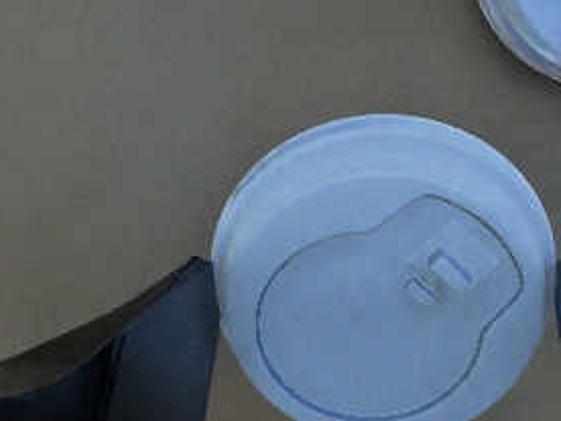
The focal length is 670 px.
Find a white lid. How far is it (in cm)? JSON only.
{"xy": [318, 277], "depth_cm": 13.6}
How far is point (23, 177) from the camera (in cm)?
20.0
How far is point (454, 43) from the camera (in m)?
0.187
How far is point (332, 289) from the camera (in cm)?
13.7
